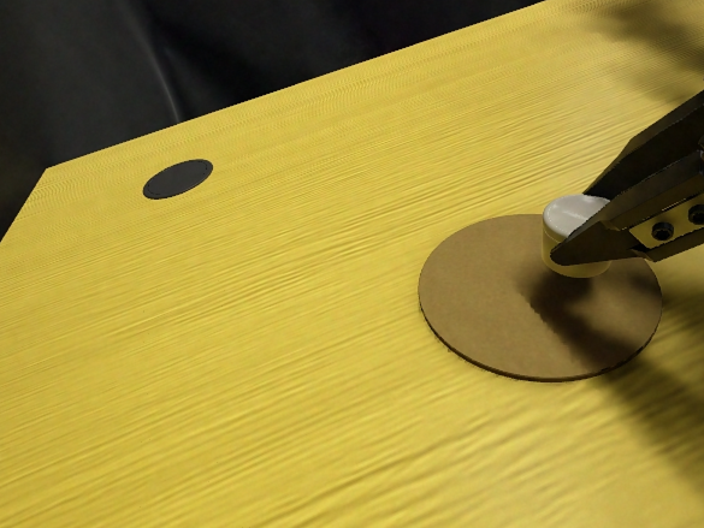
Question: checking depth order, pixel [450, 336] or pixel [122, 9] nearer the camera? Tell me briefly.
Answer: Looks like pixel [450, 336].

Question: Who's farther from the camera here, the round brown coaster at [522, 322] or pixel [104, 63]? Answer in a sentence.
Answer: Pixel [104, 63], it's more distant.

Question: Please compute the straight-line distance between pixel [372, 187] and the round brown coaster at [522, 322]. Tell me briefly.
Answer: Approximately 14.7 cm.

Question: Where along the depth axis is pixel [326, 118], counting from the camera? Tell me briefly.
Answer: Roughly 39.2 cm from the viewpoint.

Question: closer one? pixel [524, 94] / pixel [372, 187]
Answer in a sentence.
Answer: Pixel [372, 187] is closer.

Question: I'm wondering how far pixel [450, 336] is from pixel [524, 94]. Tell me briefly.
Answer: Approximately 25.5 cm.

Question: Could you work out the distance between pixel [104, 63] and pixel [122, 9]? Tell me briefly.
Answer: 13.7 cm or so.

